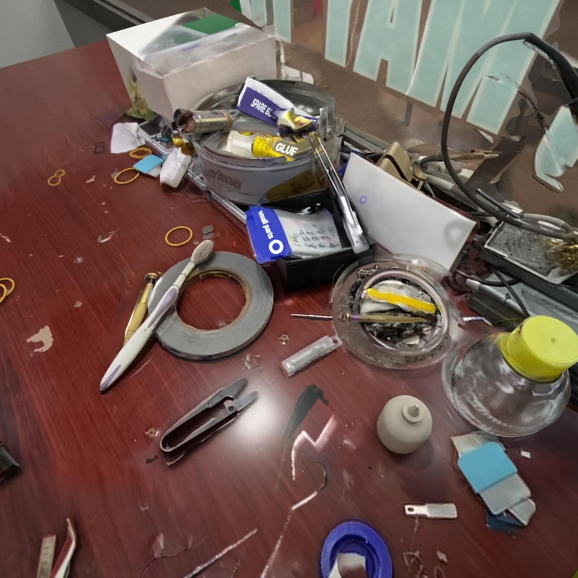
Prompt: The thread snips near (190, 441) closer than the grey tape roll near (260, 310)? (Y/N)
Response: Y

Prompt: The clear bottle near (521, 407) closer than point (524, 311)? (Y/N)
Response: Y

Prompt: Point (423, 546) closer than point (312, 204)? (Y/N)
Response: Y

Prompt: The blue tape roll near (329, 549) closer than point (15, 167)? (Y/N)
Response: Y

Prompt: Point (428, 450) closer than point (462, 324)? (Y/N)
Response: Y

